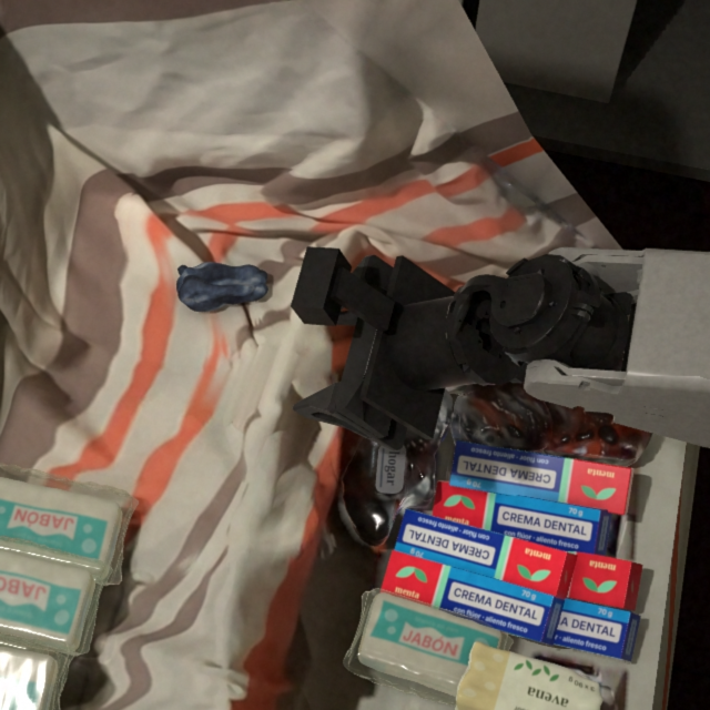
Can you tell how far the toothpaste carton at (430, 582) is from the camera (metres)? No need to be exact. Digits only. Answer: 1.4
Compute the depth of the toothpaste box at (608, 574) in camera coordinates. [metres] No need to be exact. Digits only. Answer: 1.4
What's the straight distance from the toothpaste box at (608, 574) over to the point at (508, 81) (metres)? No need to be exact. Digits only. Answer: 1.0
